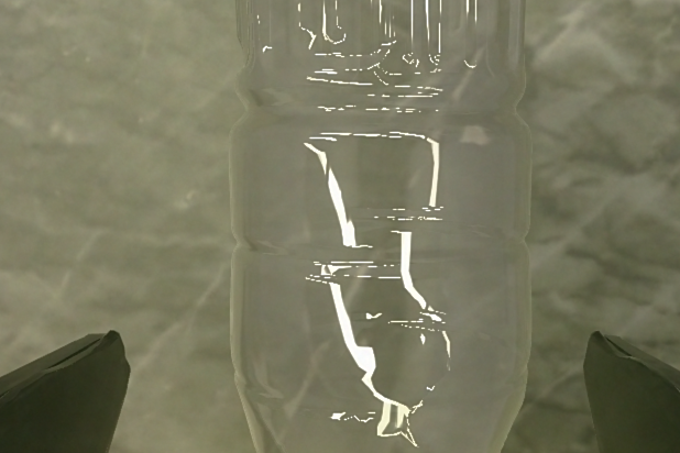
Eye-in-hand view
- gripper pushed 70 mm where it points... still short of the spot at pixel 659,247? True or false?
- False
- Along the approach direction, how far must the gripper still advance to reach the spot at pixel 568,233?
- About 50 mm
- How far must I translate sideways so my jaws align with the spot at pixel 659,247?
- Right by 74 mm
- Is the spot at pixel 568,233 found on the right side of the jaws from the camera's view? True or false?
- True
